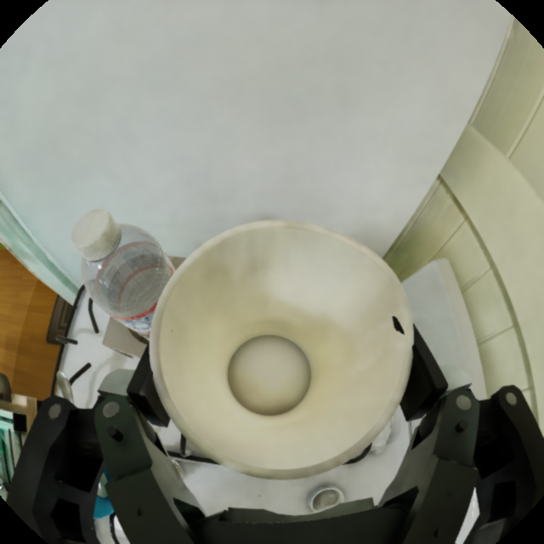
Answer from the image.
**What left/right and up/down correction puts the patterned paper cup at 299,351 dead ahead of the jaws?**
Correction is 0.6 inches right and 2.7 inches down.

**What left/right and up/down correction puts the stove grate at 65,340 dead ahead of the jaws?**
Correction is 11.6 inches left and 5.4 inches down.

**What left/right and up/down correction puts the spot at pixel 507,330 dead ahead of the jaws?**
Correction is 11.4 inches right and 3.7 inches down.

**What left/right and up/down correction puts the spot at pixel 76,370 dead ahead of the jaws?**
Correction is 11.6 inches left and 7.4 inches down.

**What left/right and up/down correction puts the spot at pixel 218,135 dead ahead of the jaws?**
Correction is 2.3 inches left and 3.1 inches up.

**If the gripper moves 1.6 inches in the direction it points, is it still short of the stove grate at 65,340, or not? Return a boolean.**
true

